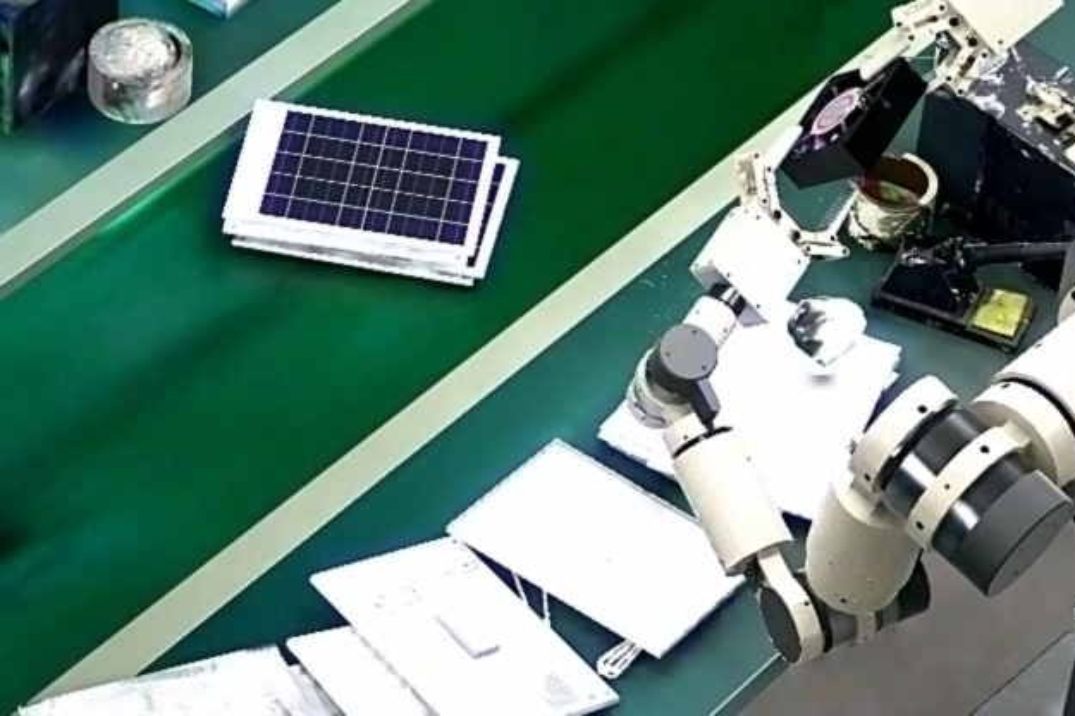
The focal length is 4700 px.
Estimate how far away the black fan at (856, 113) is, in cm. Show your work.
Physical size ≈ 15.2 cm
Endpoints: (807, 187), (896, 56)
Size in the image = √((896 − 807)² + (187 − 56)²) = 158 px
Distance = focal length × physical size ÷ size in the image = 4700 × 15.2 ÷ 158 = 452.2 cm
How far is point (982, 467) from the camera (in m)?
3.915
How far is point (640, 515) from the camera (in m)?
4.495
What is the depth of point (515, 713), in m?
4.251
